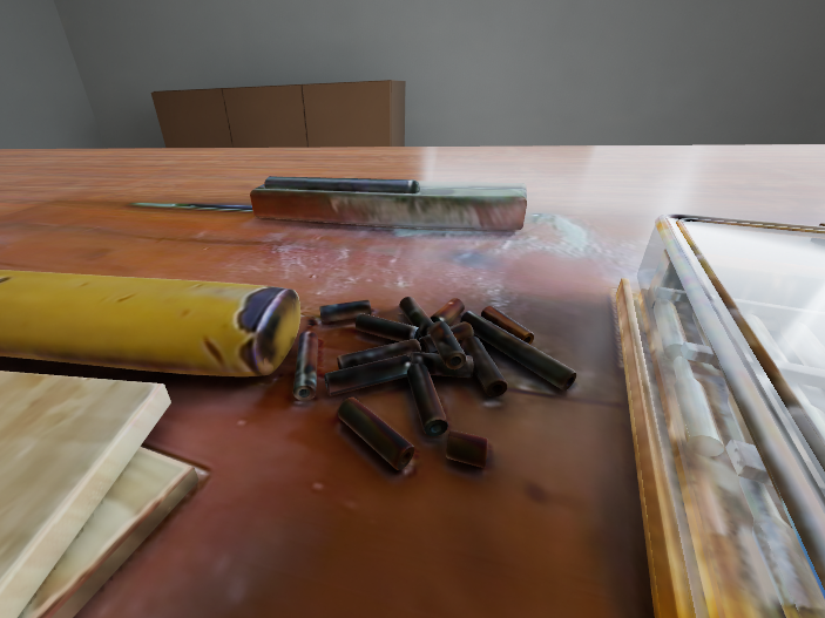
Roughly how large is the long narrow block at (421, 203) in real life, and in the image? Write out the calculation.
Actual span ≈ 13.5 cm
Edges: (251, 198), (526, 207)
Span in pixels = √((526 - 251)² + (207 - 198)²) = 275 px
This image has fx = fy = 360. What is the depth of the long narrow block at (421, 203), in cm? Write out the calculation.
Distance = focal length × actual span / span in pixels = 360 × 13.5 / 275 = 17.7 cm
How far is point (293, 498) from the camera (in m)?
0.06
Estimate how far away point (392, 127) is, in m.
1.65
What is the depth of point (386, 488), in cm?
6.2
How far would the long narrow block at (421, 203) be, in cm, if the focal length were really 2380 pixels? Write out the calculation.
Distance = focal length × actual span / span in pixels = 2380 × 13.5 / 275 = 116.8 cm
